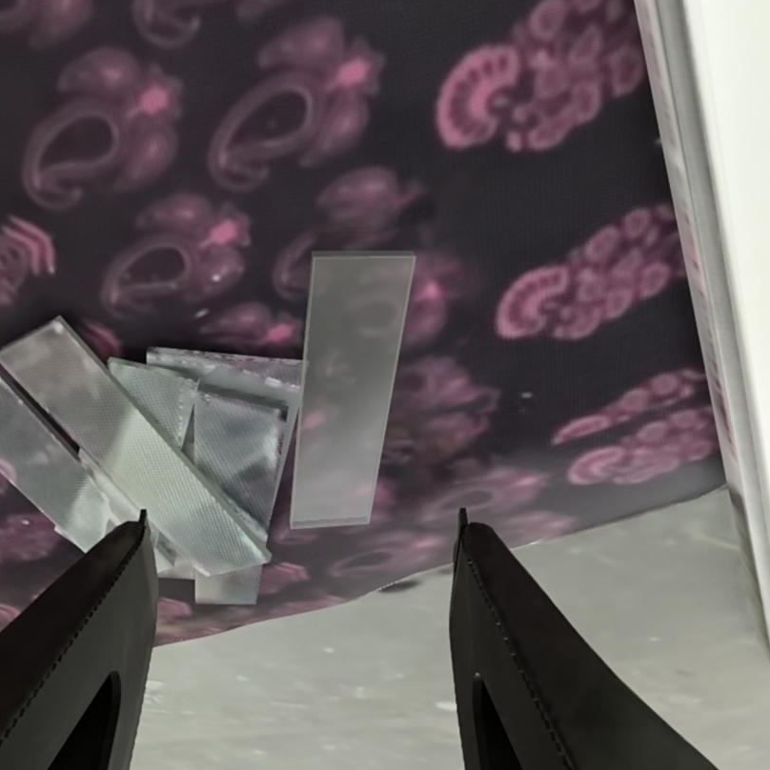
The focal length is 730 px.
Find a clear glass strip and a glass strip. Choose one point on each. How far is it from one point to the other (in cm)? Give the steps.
Clear glass strip: pixel (345, 412), depth: about 21.4 cm
Glass strip: pixel (162, 397), depth: about 20.8 cm
Offset in the image plane: about 5.3 cm
Depth offset = 21.4 - 20.8 = 0.6 cm
Straight-line distance = sqrt(offset in the image plane^2 + depth offset^2) = sqrt(5.3^2 + 0.6^2) = 5.3 cm
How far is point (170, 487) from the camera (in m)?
0.22
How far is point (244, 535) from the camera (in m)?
0.23
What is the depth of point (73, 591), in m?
0.08
